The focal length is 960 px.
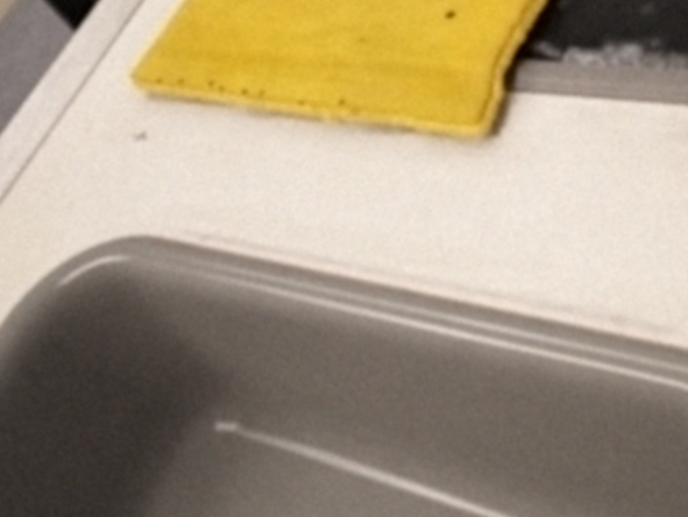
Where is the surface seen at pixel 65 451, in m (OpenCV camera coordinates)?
(-0.065, 0.045, 0.238)

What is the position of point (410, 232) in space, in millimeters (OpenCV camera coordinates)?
(13, -5, 193)

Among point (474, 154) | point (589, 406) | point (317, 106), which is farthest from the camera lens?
point (317, 106)

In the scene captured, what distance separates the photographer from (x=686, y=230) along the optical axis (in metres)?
0.164

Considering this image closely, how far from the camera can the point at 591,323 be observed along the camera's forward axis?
0.163 meters

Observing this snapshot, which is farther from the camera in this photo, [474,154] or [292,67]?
[292,67]

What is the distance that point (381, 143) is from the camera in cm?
21.0

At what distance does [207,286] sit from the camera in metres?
0.209

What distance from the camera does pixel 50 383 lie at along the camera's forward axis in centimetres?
23.2

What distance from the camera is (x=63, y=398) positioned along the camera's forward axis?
9.27 inches

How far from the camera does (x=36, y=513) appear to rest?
23.4cm

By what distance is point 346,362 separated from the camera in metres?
0.201

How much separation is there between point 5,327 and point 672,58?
158 millimetres

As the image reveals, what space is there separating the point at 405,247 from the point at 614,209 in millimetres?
42

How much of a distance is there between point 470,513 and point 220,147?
10.3cm

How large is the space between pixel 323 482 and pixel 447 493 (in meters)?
0.034
